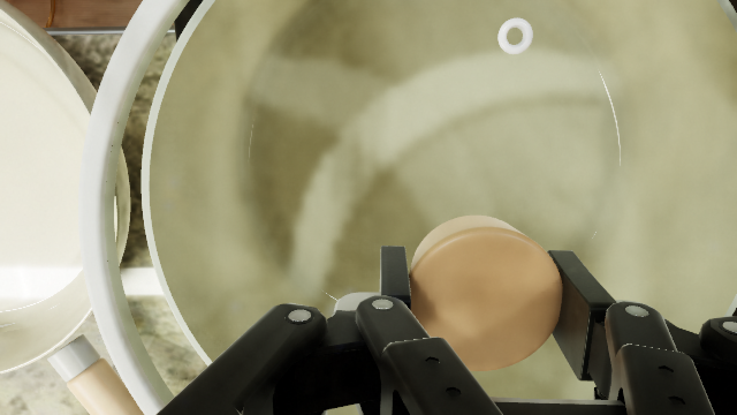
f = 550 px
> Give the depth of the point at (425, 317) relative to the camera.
Roughly 15.5 cm.
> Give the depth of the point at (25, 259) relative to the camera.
Roughly 42.2 cm.
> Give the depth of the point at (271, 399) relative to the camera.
Roughly 10.3 cm.
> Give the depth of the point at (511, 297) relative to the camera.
Roughly 15.2 cm.
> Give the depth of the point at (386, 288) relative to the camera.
Roughly 13.8 cm.
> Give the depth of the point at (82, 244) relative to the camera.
Roughly 17.1 cm.
